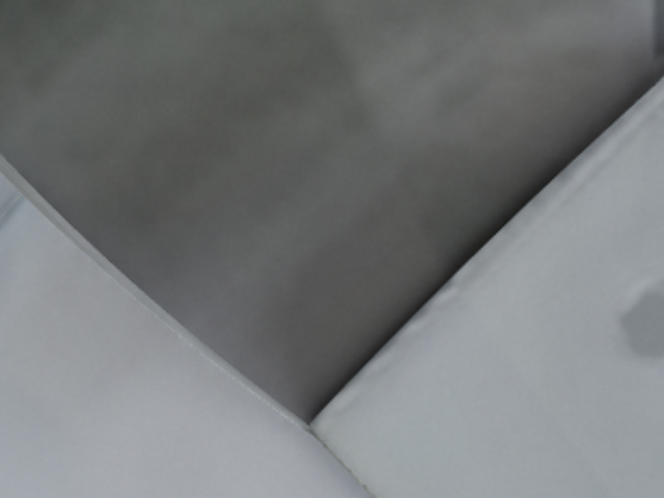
Q: Say whether the spot at pixel (100, 281) sits closer to the lens than the spot at pixel (486, 481) does. Return a boolean.
A: false
Q: Say whether the spot at pixel (494, 475) sits closer to the lens than the spot at pixel (212, 395) does. Return a boolean.
A: true
Q: Say whether the spot at pixel (380, 266) sits closer to the lens than the spot at pixel (632, 358) does. Return a boolean.
A: false
Q: camera to the spot at pixel (389, 249) distance pls
[millimeters]
A: 154 millimeters or so.
Q: distance the spot at pixel (380, 266) and the spot at pixel (389, 249)
[millimeters]
A: Roughly 5 millimeters.
Q: Measure the spot at pixel (100, 281) to the spot at pixel (212, 395), straight line. [millimeters]
A: About 120 millimeters, straight-line.
